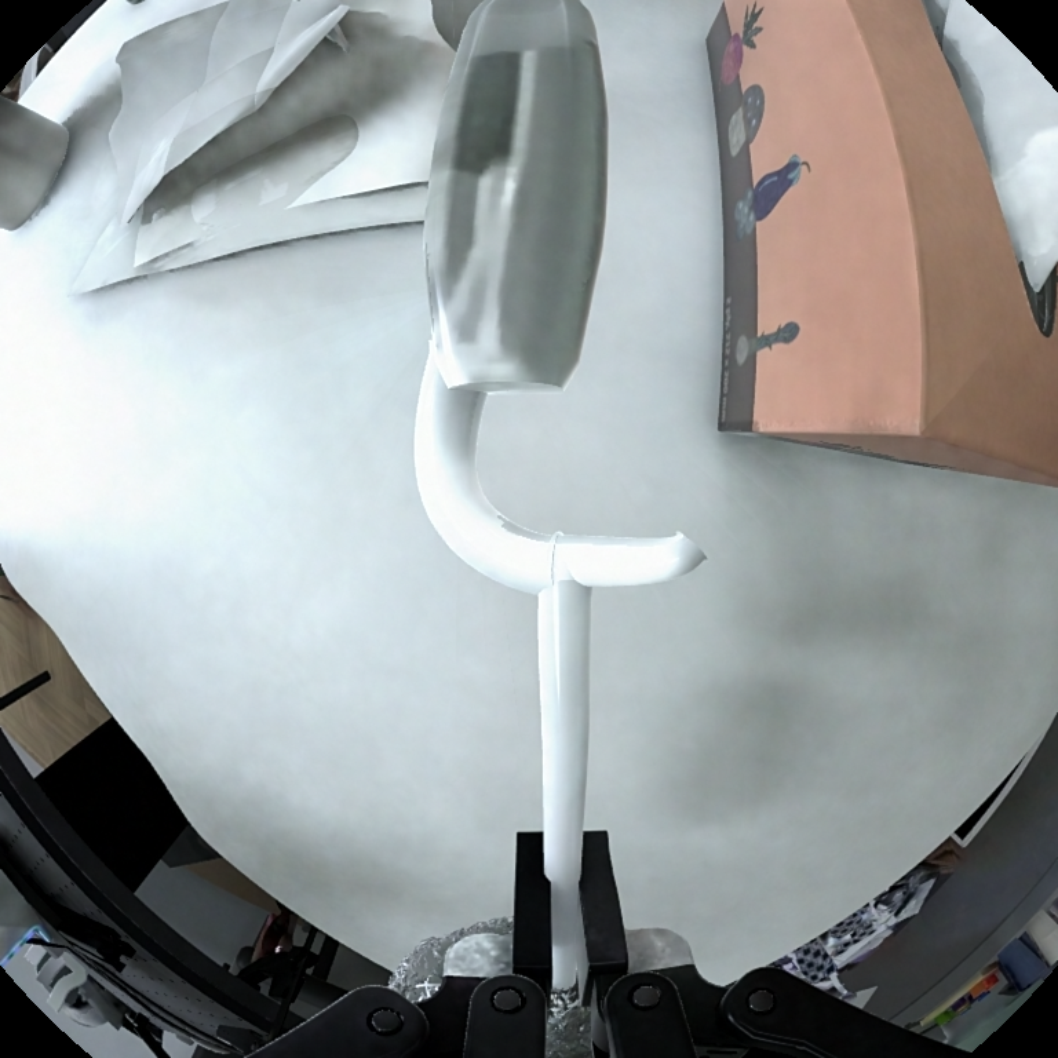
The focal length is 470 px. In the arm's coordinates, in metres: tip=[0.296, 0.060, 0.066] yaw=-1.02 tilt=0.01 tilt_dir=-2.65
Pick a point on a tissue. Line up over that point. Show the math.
Tissue: pixel (234, 84)
Spot straight below the gripper: (544, 646)
Gap right in the image: about -0.135 m
Gap up in the image: about 0.261 m
Image right, in the arm's axes = (cos(yaw), sin(yaw)) = (cos(-1.02), sin(-1.02)) = (0.523, -0.852)
Image up, in the arm's axes = (-sin(yaw), cos(yaw)) = (0.852, 0.523)
Move = gap right * image right + gap up * image up = -0.135 * (0.523, -0.852) + 0.261 * (0.852, 0.523) = (0.152, 0.252) m
New position = tip + move = (0.296, 0.060) + (0.152, 0.252) = (0.448, 0.312) m
Distance to move = sqrt(0.152^2 + 0.252^2) = 0.294 m
Lined up already (within 0.02 m)? 0.294 >= 0.02, so no
